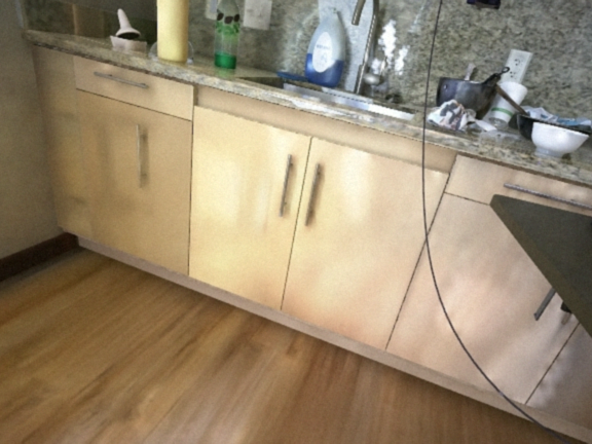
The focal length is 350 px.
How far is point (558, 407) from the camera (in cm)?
106.1
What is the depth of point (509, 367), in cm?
106.1
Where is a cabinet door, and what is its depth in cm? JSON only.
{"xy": [253, 199], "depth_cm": 111.5}
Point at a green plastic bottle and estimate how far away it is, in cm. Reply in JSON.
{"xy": [227, 58], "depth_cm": 125.4}
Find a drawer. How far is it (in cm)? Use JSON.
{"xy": [88, 72], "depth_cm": 112.5}
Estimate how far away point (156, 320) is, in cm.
127.7
